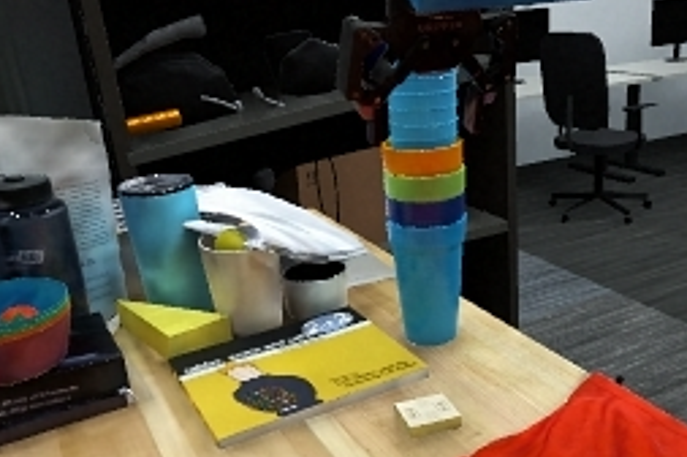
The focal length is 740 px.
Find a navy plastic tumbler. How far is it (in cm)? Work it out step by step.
Pixel: (449, 208)
Opposite edges: (386, 213), (464, 210)
Apparent span = √((464 - 386)² + (213 - 210)²) = 78 px
Real span ≈ 8.4 cm
Distance from the camera = focal length · real span / apparent span = 740 · 8.4 / 78 = 79.7 cm
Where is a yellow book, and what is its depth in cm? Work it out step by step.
Pixel: (234, 406)
Opposite edges: (193, 404), (390, 338)
Apparent span = √((390 - 193)² + (404 - 338)²) = 208 px
Real span ≈ 22.6 cm
Distance from the camera = focal length · real span / apparent span = 740 · 22.6 / 208 = 80.4 cm
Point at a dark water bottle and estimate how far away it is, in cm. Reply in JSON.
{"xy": [31, 208], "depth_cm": 81.0}
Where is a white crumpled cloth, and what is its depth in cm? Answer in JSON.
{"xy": [281, 232], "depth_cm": 88.7}
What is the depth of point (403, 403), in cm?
72.7
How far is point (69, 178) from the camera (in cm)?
90.5
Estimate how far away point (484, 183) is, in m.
2.064
